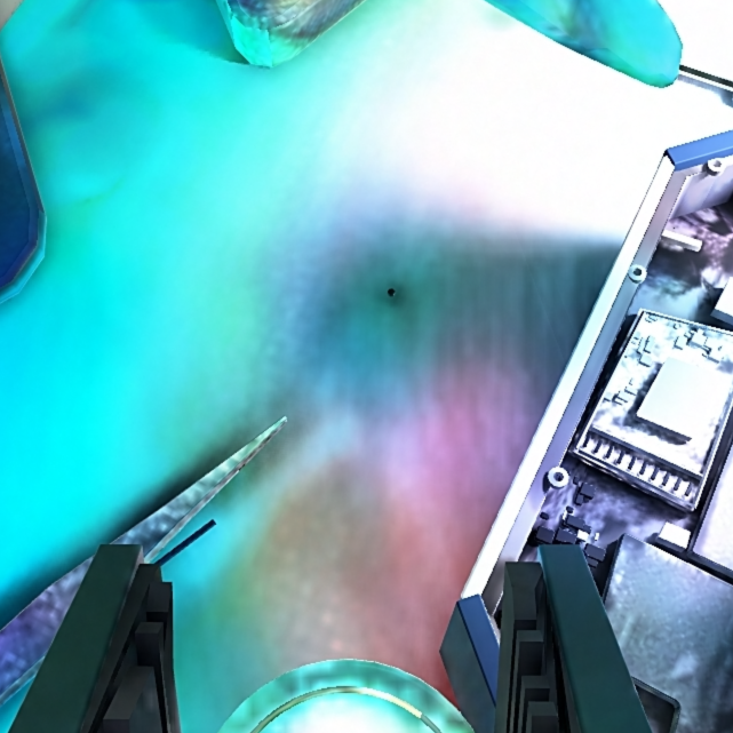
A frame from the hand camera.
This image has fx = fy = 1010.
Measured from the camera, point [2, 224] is 9.1in away.
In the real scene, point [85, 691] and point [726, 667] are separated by 4.7in, point to point.
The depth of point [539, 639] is 3.4in.
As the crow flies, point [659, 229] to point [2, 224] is 5.7in.
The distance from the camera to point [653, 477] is 7.1in.
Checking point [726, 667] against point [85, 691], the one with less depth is point [85, 691].
